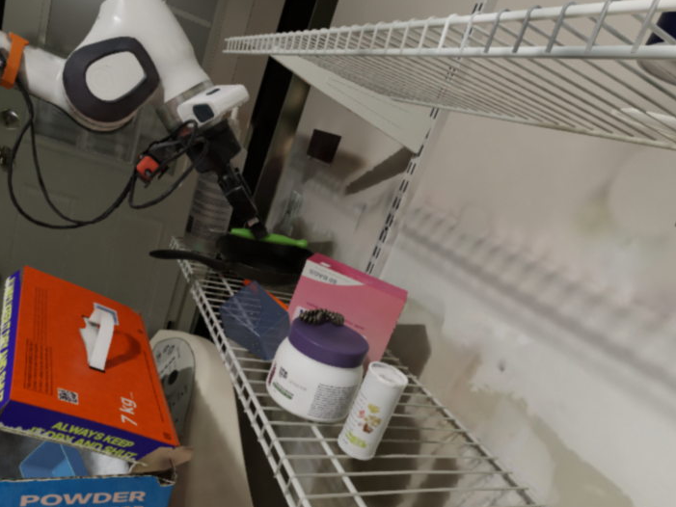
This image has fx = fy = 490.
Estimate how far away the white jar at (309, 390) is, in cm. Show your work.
Physical size ≈ 6.5 cm
Edges: (299, 417), (320, 362)
Apparent size = sqrt((320 - 299)^2 + (417 - 362)^2) = 59 px
Distance from the camera = focal length * physical size / apparent size = 490 * 6.5 / 59 = 54.0 cm
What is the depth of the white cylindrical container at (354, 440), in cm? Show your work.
Physical size ≈ 3.9 cm
Edges: (351, 409), (387, 425)
Apparent size = sqrt((387 - 351)^2 + (425 - 409)^2) = 39 px
Distance from the camera = focal length * physical size / apparent size = 490 * 3.9 / 39 = 49.0 cm
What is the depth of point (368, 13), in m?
1.090
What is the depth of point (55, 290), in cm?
59.9
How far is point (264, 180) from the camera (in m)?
1.373
